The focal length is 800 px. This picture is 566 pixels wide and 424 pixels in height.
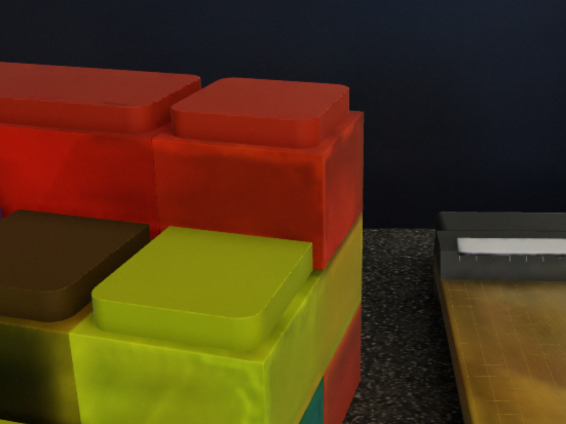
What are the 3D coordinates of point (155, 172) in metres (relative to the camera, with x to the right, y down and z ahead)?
(-0.070, -0.022, 0.449)

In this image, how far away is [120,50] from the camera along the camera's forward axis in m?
0.784

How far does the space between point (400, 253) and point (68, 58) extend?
1.216ft

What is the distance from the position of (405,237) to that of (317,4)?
24.5 cm

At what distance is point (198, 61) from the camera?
0.781m

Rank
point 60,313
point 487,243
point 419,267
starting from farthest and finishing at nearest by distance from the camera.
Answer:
point 419,267 → point 487,243 → point 60,313

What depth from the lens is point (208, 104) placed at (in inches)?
17.72

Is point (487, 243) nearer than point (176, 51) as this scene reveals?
Yes

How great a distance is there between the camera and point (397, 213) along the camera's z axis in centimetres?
82.2

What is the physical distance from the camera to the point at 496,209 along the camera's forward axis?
812 millimetres

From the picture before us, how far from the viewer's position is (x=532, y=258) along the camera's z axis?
1.955 feet

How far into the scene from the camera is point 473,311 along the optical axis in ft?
1.811

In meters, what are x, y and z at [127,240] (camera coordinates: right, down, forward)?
(-0.083, 0.016, 0.441)

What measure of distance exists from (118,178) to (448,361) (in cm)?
28.4

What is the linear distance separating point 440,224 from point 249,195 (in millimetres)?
281

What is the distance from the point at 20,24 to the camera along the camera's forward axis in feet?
2.567

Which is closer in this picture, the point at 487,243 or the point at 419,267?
the point at 487,243
